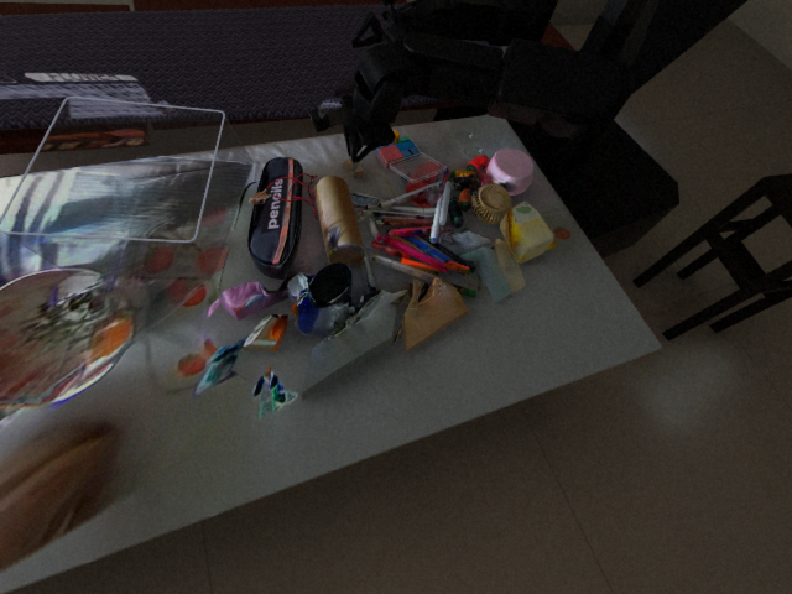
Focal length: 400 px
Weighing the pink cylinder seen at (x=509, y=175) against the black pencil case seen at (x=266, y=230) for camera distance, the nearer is the black pencil case.
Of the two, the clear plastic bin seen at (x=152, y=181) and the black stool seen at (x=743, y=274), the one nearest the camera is the clear plastic bin.
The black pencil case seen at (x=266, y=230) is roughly 0.091 meters across.
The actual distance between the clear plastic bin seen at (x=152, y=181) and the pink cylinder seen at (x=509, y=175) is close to 0.685 meters.
